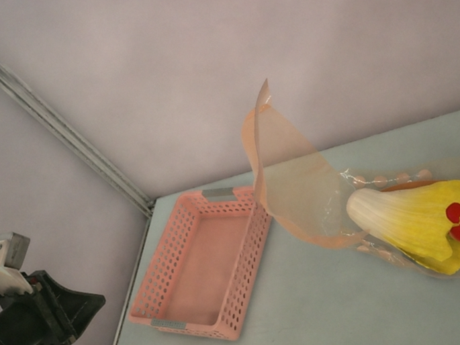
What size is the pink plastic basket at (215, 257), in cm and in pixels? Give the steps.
Actual size ≈ 30.2 cm
Edge pixels: (181, 333), (221, 187)
Apparent size = √((221 - 181)² + (333 - 187)²) = 151 px
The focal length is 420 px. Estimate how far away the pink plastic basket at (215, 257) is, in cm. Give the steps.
Distance from the camera = focal length × actual size / apparent size = 420 × 30.2 / 151 = 84.0 cm
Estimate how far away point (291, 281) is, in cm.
77.6
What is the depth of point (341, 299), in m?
0.71
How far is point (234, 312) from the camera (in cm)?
74.2
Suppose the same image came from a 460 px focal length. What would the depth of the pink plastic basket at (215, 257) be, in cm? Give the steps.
Distance from the camera = focal length × actual size / apparent size = 460 × 30.2 / 151 = 92.0 cm
